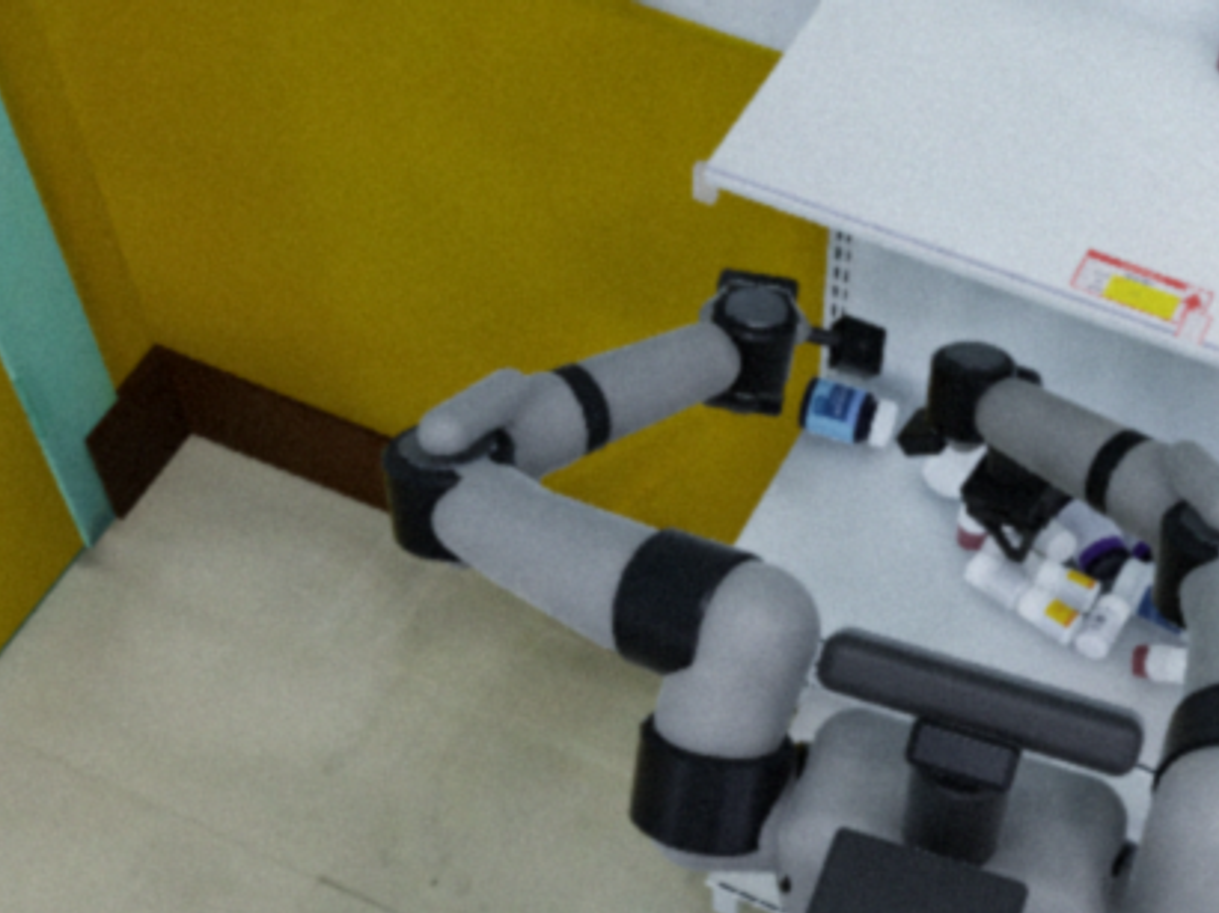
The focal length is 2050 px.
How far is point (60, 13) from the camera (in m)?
2.181
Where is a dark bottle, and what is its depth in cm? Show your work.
Position in the image: (845, 420)
Endpoints: (803, 401), (873, 421)
Size in the image = √((873 − 803)² + (421 − 401)²) = 73 px
True size ≈ 6.8 cm
Distance from the camera = focal length × true size ÷ size in the image = 2050 × 6.8 ÷ 73 = 191.0 cm
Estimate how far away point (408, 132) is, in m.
2.090
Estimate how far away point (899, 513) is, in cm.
189.9
